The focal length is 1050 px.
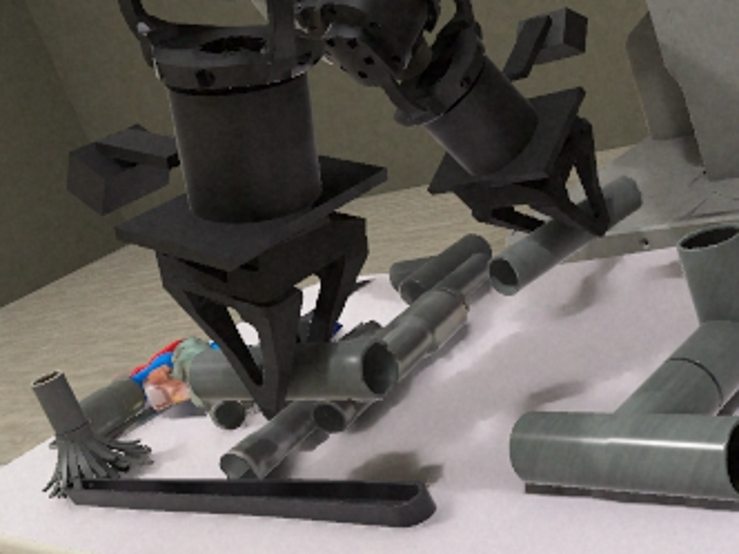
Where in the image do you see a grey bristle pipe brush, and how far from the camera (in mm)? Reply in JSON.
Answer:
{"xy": [74, 457], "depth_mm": 661}

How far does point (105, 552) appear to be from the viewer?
1.859ft

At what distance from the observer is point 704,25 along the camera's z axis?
83.4 centimetres

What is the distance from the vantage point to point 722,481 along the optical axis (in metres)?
0.37

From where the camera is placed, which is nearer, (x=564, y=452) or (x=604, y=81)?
(x=564, y=452)

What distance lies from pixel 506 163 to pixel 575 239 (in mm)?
80

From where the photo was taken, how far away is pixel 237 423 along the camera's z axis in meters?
0.68

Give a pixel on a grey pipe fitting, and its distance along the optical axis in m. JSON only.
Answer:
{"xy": [717, 265], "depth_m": 0.462}

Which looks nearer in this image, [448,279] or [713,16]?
[448,279]

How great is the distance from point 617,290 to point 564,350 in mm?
85

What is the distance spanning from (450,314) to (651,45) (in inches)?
20.34

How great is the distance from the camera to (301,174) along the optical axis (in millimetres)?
433

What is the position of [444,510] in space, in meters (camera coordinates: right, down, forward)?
(0.034, 0.105, 0.469)

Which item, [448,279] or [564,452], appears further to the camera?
[448,279]

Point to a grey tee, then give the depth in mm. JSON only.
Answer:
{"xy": [602, 454], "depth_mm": 411}

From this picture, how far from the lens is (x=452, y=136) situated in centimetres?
62.9

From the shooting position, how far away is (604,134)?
234.6 cm

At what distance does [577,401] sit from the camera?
1.723 ft

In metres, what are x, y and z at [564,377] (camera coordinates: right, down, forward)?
(0.105, 0.054, 0.561)

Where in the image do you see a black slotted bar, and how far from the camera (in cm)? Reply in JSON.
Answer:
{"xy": [279, 492], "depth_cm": 54.3}

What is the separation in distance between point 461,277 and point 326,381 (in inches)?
12.37
